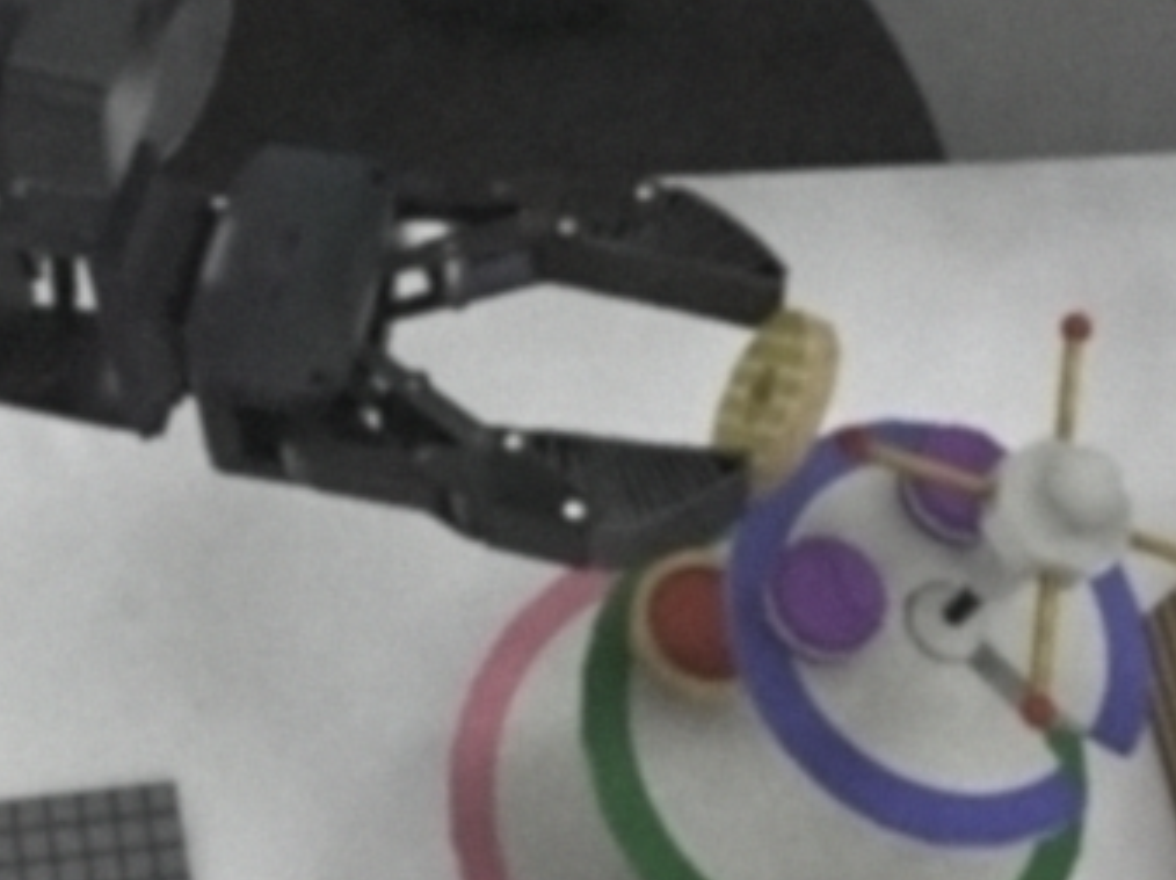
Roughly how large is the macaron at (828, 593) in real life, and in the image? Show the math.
Real size: about 3.8 cm
Edge pixels: (779, 643), (866, 556)
Size in pixels = sqrt((866 - 779)^2 + (643 - 556)^2) = 123 px
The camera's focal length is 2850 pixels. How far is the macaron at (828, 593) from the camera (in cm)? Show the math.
Distance = focal length * real size / size in pixels = 2850 * 3.8 / 123 = 88.0 cm
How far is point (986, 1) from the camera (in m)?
2.41
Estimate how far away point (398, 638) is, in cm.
110.6
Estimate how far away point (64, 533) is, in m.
1.09
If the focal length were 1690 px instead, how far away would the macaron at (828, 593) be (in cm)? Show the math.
Distance = focal length * real size / size in pixels = 1690 * 3.8 / 123 = 52.2 cm
